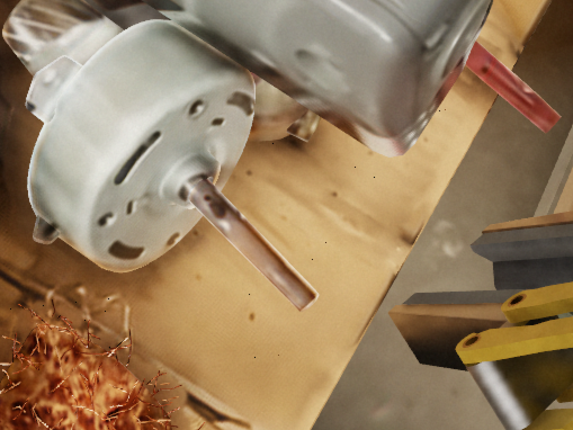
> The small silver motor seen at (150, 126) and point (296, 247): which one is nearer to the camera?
The small silver motor seen at (150, 126).
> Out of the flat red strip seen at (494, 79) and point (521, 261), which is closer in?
Point (521, 261).
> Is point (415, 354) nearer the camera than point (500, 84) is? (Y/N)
Y.
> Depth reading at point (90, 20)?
About 402mm.
